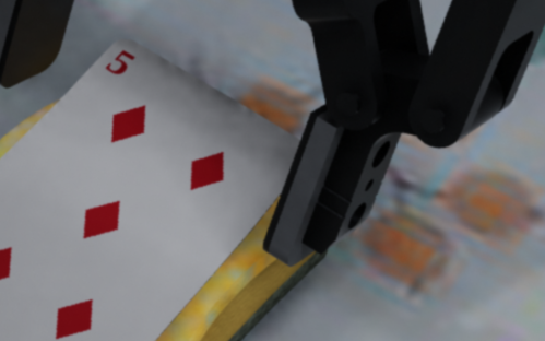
I want to know how far the spot at [263, 334] is from the camera.
(A) 1.203m
(B) 0.811m
(C) 0.547m
(C)
How far away from the viewer does the spot at [536, 223] sit?
(A) 1.252m
(B) 0.574m
(B)
Estimate the camera's range to the spot at [276, 34].
(A) 0.606m
(B) 0.217m
(C) 0.362m
(A)
